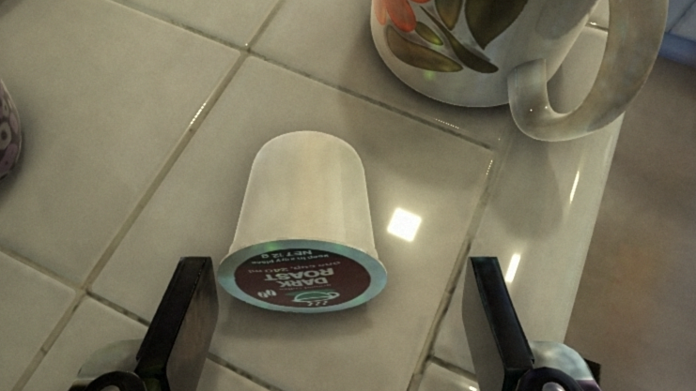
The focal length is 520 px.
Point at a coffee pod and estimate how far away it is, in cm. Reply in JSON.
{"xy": [285, 256], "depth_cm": 14.1}
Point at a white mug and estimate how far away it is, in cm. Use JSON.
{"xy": [508, 15], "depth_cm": 15.9}
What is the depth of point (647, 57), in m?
0.13
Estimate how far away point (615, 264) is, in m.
1.12
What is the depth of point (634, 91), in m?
0.14
